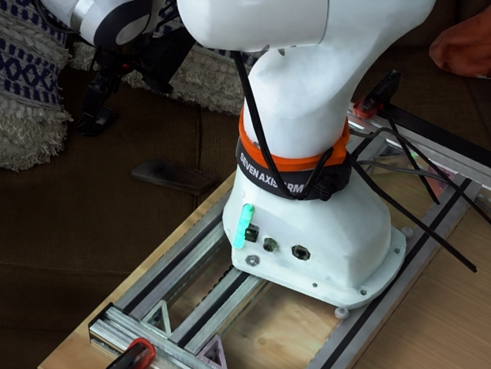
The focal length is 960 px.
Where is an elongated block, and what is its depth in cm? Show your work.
Location: (188, 178)
Edge pixels: (138, 166), (213, 187)
Size in the image = √((213 − 138)² + (187 − 166)²) = 78 px
Real size ≈ 13.1 cm
Distance from the camera = focal length × real size / size in the image = 960 × 13.1 / 78 = 161.2 cm
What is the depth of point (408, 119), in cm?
132.5
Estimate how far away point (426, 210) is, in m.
1.255
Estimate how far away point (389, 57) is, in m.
1.912
